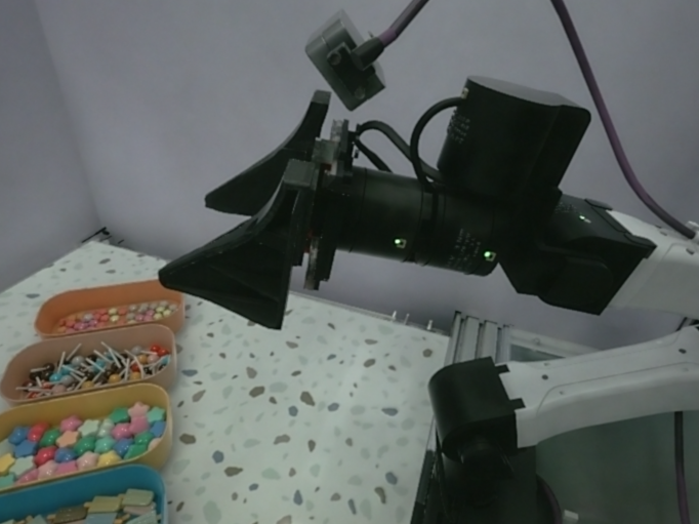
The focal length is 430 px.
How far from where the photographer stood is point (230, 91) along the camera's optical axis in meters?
0.658

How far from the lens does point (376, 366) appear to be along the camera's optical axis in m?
0.620

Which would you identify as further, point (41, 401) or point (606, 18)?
point (41, 401)

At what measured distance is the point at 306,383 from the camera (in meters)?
0.589

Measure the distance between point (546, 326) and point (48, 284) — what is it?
819 mm

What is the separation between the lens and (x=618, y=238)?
0.883 feet

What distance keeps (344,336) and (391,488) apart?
0.783ft

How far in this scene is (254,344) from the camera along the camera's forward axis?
644 millimetres

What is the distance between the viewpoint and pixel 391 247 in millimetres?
270

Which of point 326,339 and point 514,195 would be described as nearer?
point 514,195

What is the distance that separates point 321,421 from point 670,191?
519 millimetres

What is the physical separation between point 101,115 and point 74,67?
0.082m

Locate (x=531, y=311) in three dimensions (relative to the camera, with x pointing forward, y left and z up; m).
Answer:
(0.680, -0.288, -0.078)

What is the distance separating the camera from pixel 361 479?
0.482m

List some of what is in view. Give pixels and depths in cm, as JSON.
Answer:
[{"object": "orange box", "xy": [148, 293], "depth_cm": 69.5}, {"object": "ice lolly", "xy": [98, 521], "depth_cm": 42.1}, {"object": "pink box", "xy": [16, 364], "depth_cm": 54.7}, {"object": "yellow box", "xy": [104, 403], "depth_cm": 51.7}]

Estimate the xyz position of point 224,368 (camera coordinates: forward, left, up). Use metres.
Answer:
(0.603, 0.171, -0.147)

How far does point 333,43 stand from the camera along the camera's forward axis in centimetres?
21.7

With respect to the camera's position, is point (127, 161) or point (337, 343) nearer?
point (337, 343)
